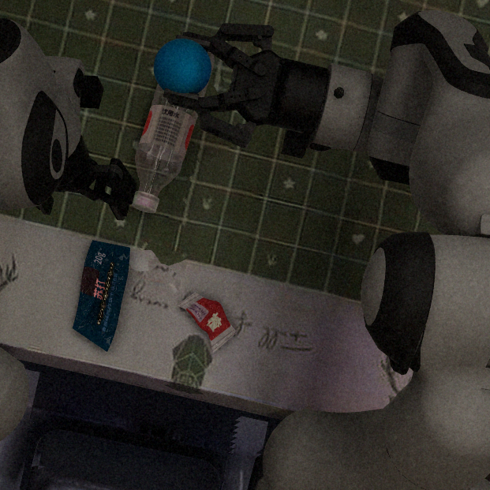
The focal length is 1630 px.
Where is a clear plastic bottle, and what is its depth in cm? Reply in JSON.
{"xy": [172, 121], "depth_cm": 197.4}
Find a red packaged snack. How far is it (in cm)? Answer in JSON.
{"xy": [202, 314], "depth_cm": 200.0}
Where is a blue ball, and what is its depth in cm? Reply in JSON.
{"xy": [184, 62], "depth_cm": 175.6}
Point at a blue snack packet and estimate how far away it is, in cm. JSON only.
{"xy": [85, 320], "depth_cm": 198.0}
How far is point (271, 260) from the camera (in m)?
2.03
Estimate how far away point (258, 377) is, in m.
2.01
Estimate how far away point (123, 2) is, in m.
2.04
